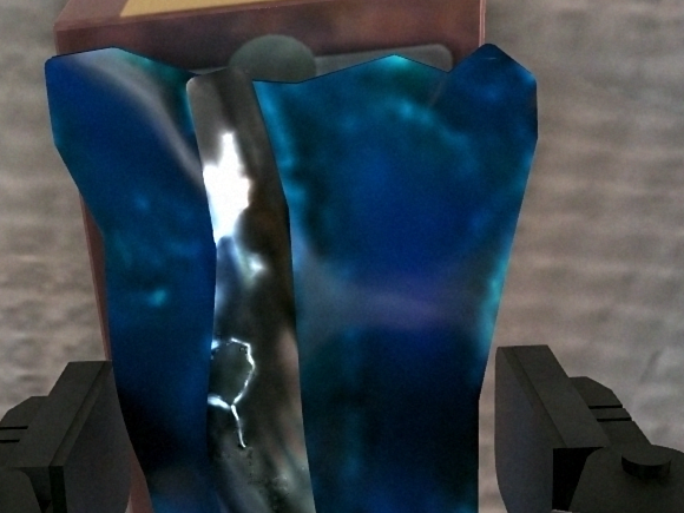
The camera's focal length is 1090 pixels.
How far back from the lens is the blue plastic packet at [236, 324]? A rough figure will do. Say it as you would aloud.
Thirteen centimetres.
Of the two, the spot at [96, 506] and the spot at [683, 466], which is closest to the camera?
The spot at [683, 466].
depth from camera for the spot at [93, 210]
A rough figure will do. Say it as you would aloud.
Fourteen centimetres.
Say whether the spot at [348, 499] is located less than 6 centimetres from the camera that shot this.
No.
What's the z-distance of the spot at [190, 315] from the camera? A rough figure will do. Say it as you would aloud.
Thirteen centimetres.
